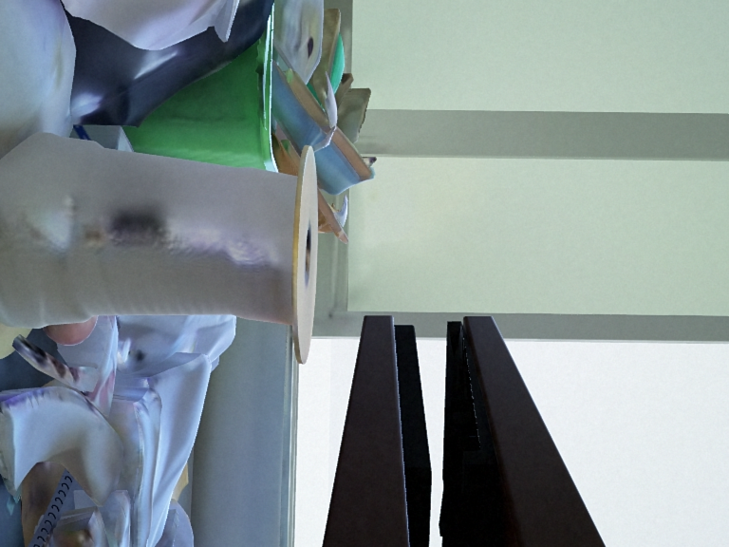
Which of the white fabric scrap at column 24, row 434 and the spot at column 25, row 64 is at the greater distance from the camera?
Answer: the white fabric scrap at column 24, row 434
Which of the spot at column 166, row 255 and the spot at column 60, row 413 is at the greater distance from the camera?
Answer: the spot at column 60, row 413
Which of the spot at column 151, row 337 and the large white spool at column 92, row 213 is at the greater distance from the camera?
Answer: the spot at column 151, row 337
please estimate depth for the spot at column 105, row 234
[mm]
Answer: 406 millimeters
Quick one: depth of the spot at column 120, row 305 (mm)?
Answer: 419 millimeters
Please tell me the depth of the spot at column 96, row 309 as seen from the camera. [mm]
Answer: 421 millimeters
